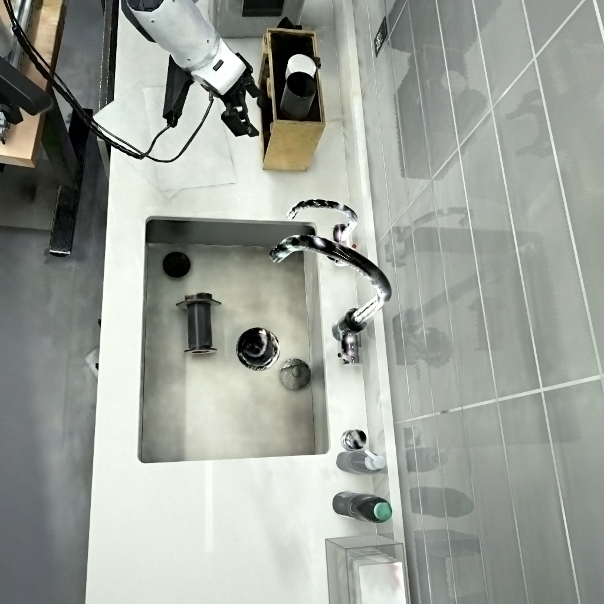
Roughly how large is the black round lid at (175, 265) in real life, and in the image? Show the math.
True span ≈ 7.1 cm
Edges: (162, 265), (190, 265)
Span in pixels = 190 − 162 = 28 px
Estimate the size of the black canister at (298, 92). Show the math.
True span ≈ 10.1 cm
Edges: (292, 120), (304, 72)
Span in pixels = √((304 − 292)² + (120 − 72)²) = 49 px
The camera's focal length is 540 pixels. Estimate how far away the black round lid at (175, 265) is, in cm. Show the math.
Distance from the camera = focal length × true span ÷ span in pixels = 540 × 7.1 ÷ 28 = 136.9 cm
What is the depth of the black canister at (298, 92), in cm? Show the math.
Distance from the camera = focal length × true span ÷ span in pixels = 540 × 10.1 ÷ 49 = 111.3 cm
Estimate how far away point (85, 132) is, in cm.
212.0
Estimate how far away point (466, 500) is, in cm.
84.5
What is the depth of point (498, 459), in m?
0.76
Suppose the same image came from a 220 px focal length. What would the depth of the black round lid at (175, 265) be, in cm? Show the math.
Distance from the camera = focal length × true span ÷ span in pixels = 220 × 7.1 ÷ 28 = 55.8 cm
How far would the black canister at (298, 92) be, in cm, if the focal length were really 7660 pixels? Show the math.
Distance from the camera = focal length × true span ÷ span in pixels = 7660 × 10.1 ÷ 49 = 1578.9 cm
